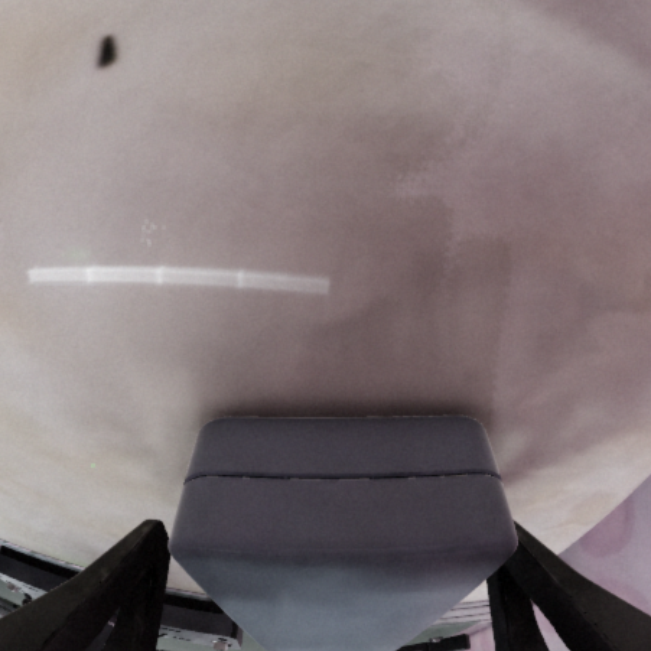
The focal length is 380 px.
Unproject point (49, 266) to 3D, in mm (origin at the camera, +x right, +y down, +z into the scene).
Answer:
(-52, -13, 59)

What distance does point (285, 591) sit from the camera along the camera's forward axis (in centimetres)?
6.8

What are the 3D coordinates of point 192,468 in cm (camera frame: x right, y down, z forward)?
(-2.7, 2.8, 6.9)

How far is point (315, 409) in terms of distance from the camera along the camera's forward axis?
81 mm

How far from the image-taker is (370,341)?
0.070 meters

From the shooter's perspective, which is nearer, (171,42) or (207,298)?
(171,42)

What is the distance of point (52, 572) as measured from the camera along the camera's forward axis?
0.571ft

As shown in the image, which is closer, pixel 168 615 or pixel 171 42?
pixel 171 42

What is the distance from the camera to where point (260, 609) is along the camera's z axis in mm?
80

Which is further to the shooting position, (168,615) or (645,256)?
(168,615)

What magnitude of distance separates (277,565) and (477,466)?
42 mm

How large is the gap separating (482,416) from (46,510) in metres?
0.173

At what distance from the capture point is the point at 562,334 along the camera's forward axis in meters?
0.069

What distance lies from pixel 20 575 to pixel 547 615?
0.973 ft

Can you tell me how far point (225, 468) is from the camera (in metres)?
0.067

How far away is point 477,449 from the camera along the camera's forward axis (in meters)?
0.071

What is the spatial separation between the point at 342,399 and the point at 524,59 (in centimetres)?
7.1
